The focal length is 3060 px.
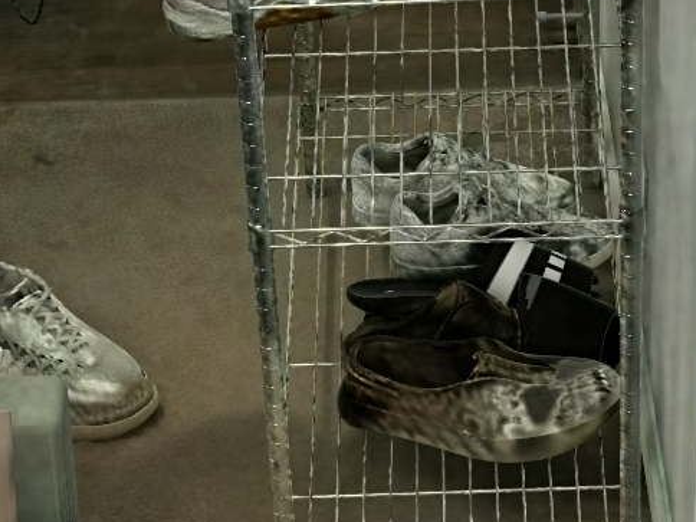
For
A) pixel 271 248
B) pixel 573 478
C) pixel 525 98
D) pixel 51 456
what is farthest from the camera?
pixel 525 98

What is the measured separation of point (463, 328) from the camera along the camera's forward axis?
11.608 ft

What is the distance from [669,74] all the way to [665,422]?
1.428 ft

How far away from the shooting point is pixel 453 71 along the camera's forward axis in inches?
172.86

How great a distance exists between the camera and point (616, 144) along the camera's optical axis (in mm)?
4047

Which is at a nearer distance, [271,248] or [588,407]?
[271,248]

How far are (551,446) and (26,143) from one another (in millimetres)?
1150

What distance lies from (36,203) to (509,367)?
0.978 meters

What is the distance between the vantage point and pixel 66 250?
4.064m

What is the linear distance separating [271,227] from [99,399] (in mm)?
700

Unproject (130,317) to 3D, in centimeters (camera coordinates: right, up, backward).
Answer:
(-28.1, -7.2, -394.2)

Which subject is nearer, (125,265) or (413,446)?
(413,446)

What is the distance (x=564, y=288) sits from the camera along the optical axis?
3.548 meters

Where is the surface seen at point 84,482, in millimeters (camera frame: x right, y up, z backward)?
(-318, -267, -3678)

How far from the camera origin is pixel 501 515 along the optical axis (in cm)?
360.3

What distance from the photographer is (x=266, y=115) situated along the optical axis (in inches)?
169.69

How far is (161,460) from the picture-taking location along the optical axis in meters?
3.706
